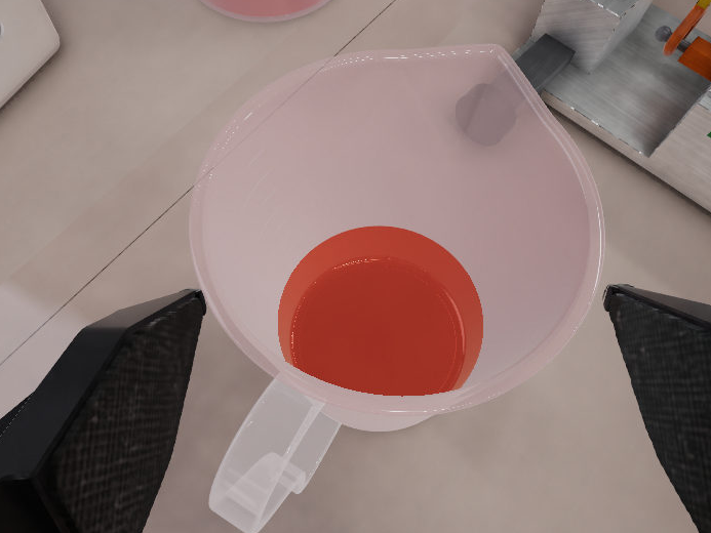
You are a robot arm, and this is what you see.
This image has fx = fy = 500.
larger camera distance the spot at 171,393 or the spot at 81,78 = spot at 81,78
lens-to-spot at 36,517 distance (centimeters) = 5.7
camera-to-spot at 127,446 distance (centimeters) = 7.2
